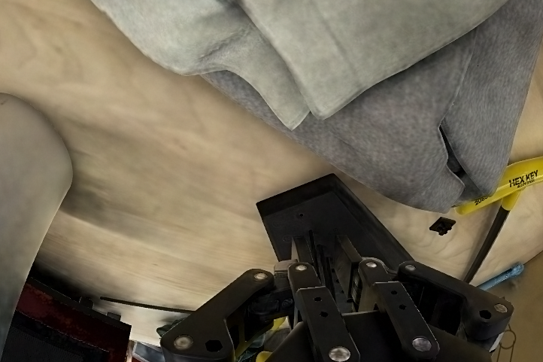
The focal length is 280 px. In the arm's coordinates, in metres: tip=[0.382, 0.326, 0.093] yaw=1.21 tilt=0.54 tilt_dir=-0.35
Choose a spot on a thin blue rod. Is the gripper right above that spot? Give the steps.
Thin blue rod: pixel (516, 270)
Where the gripper would land: (313, 222)
Gap right in the image ≈ 0.357 m
Gap up in the image ≈ -0.159 m
Image right, in the arm's axes = (cos(yaw), sin(yaw)) = (cos(1.21), sin(1.21)) = (0.353, 0.936)
Image up, in the arm's axes = (-sin(yaw), cos(yaw)) = (-0.936, 0.353)
Move = gap right · image right + gap up · image up = 0.357 · (0.353, 0.936) + (-0.159) · (-0.936, 0.353) = (0.275, 0.278) m
New position = tip + move = (0.382, 0.326) + (0.275, 0.278) = (0.657, 0.604) m
Distance to move = √(0.275² + 0.278²) = 0.391 m
Lined up (within 0.02 m)? 0.391 ≥ 0.02, so no
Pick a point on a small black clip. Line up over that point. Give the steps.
Small black clip: pixel (443, 229)
Where the gripper would land: (313, 222)
Gap right in the image ≈ 0.129 m
Gap up in the image ≈ -0.037 m
Image right, in the arm's axes = (cos(yaw), sin(yaw)) = (cos(1.21), sin(1.21)) = (0.353, 0.936)
Image up, in the arm's axes = (-sin(yaw), cos(yaw)) = (-0.936, 0.353)
Move = gap right · image right + gap up · image up = 0.129 · (0.353, 0.936) + (-0.037) · (-0.936, 0.353) = (0.080, 0.108) m
New position = tip + move = (0.382, 0.326) + (0.080, 0.108) = (0.462, 0.434) m
Distance to move = √(0.080² + 0.108²) = 0.134 m
Lined up before moving (within 0.02 m)? 0.134 ≥ 0.02, so no
